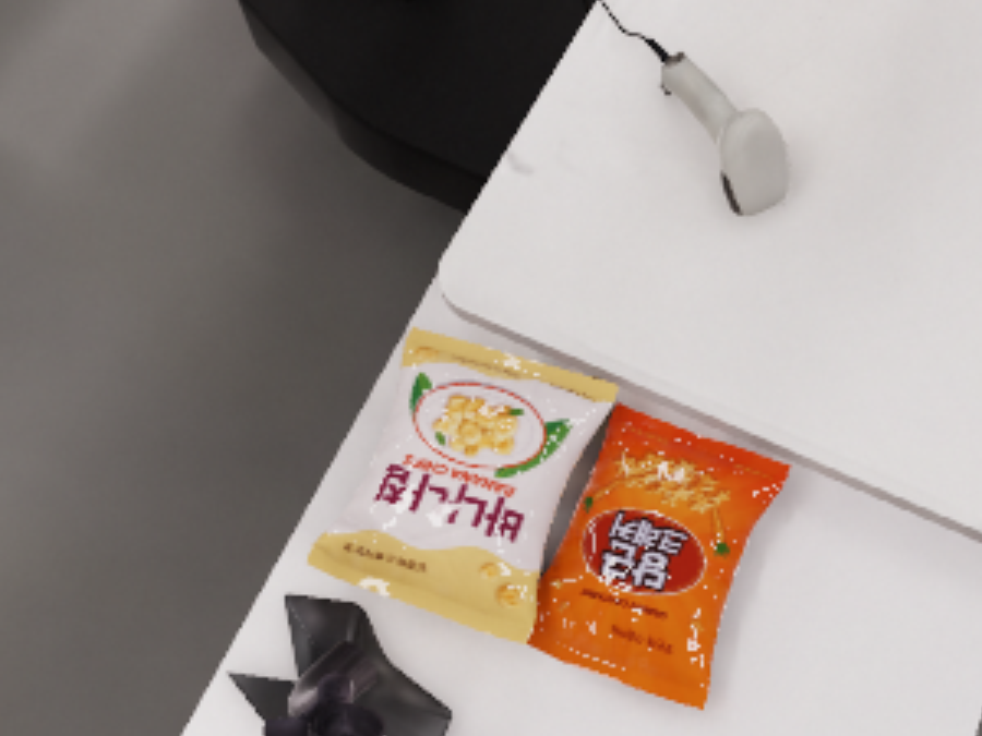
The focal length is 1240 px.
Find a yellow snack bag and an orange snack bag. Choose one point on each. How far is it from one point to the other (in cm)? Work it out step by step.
Yellow snack bag: pixel (469, 502), depth ≈ 99.4 cm
Orange snack bag: pixel (630, 616), depth ≈ 100.3 cm
Difference across the image ≈ 15.9 cm
Depth difference = 100.3 - 99.4 = 0.9 cm
Distance = √(difference across the image² + depth difference²) = √(15.9² + 0.9²) = 15.9 cm
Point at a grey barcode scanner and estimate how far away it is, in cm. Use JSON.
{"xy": [744, 175], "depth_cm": 111.4}
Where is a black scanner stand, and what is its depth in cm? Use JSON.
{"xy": [312, 711], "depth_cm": 87.6}
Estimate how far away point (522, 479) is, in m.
1.009
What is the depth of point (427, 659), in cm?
101.9
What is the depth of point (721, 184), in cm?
117.0
